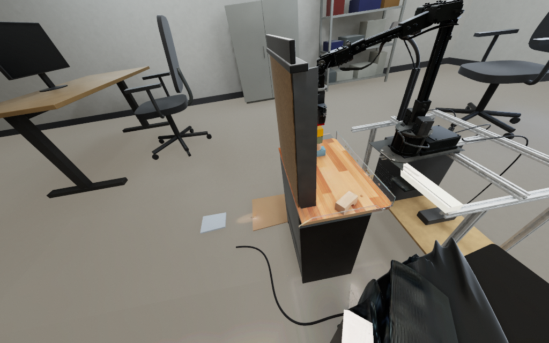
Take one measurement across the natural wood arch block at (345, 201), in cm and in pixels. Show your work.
Actual size ≈ 6.9 cm
Edges: (336, 210), (355, 194)
Size in pixels = √((355 − 336)² + (210 − 194)²) = 25 px
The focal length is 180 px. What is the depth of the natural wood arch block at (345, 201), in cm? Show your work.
Distance = focal length × actual size ÷ size in pixels = 180 × 6.9 ÷ 25 = 49.7 cm
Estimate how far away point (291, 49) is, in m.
0.285
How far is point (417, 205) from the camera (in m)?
0.917
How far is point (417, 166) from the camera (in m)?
0.815
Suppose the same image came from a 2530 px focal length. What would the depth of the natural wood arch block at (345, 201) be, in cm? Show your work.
Distance = focal length × actual size ÷ size in pixels = 2530 × 6.9 ÷ 25 = 698.3 cm
